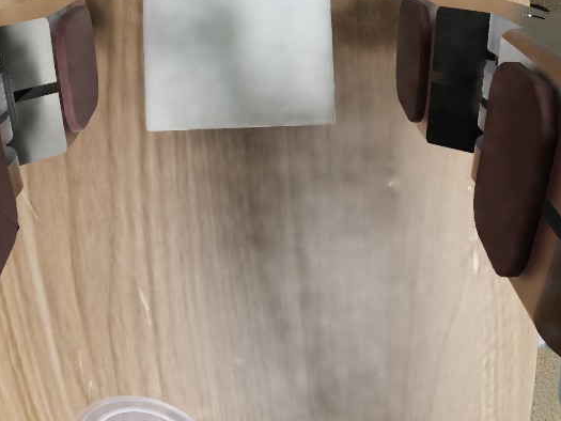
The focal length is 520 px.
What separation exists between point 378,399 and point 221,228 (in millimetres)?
102

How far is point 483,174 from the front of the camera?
8.0 centimetres

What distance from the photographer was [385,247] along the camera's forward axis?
0.204 m

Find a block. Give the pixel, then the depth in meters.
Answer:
(256, 10), 0.136 meters

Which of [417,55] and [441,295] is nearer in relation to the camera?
[417,55]

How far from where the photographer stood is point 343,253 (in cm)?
20.4

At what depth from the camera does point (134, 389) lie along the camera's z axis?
211 mm

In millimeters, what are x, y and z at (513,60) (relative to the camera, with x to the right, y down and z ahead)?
(35, -22, 71)

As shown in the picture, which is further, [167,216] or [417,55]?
[167,216]

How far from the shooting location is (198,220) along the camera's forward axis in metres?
0.198

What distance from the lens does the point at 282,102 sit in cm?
14.1

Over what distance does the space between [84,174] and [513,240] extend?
0.546 feet

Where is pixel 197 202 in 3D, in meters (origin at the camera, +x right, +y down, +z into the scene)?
(-0.032, -0.003, 0.197)

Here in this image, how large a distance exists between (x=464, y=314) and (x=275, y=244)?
87 millimetres

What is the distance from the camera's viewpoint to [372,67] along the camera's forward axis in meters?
0.191

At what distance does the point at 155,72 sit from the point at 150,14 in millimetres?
16

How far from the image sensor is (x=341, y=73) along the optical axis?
19.0 centimetres
